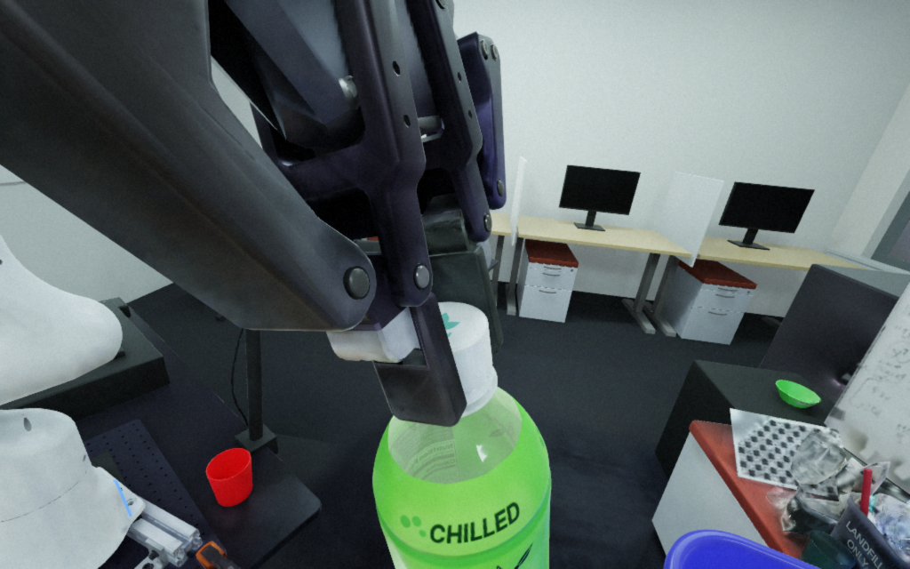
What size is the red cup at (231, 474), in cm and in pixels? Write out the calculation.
Real size ~ 10.0 cm
Edges: (222, 451), (243, 500)
Size in pixels = sqrt((243 - 222)**2 + (500 - 451)**2) = 53 px
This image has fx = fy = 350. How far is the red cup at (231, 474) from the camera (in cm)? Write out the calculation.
Depth = focal length * real size / size in pixels = 350 * 10.0 / 53 = 66.0 cm
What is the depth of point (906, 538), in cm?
73.0
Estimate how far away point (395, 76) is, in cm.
6.5
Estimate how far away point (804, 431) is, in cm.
106.2
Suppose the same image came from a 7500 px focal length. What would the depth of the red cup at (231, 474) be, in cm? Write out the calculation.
Depth = focal length * real size / size in pixels = 7500 * 10.0 / 53 = 1415.1 cm
